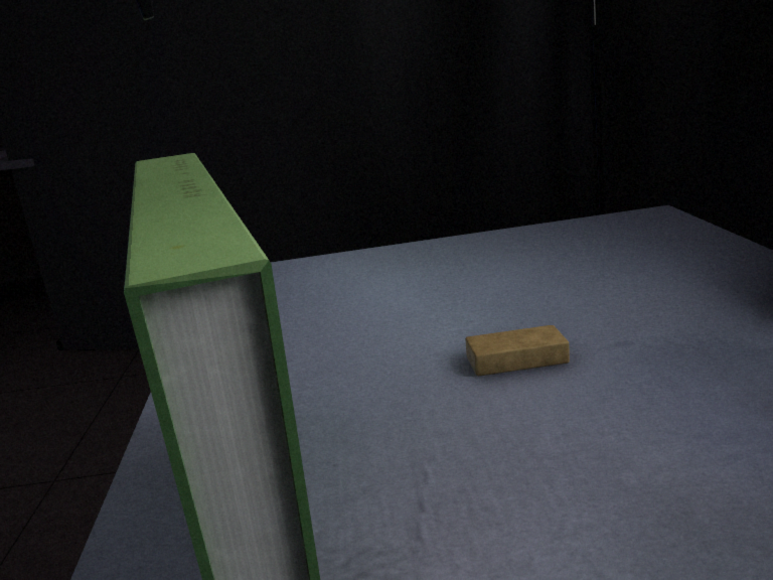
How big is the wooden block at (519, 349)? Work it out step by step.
Actual size: about 6.4 cm
Edges: (467, 357), (568, 342)
Size in the image = sqrt((568 - 467)^2 + (357 - 342)^2) = 102 px
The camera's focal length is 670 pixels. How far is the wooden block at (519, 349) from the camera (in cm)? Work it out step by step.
Distance = focal length * actual size / size in the image = 670 * 6.4 / 102 = 42.0 cm
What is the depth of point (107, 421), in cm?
201.2
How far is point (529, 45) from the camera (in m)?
1.86
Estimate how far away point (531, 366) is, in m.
0.42
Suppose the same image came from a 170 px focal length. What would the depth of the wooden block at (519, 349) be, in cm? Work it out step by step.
Distance = focal length * actual size / size in the image = 170 * 6.4 / 102 = 10.7 cm
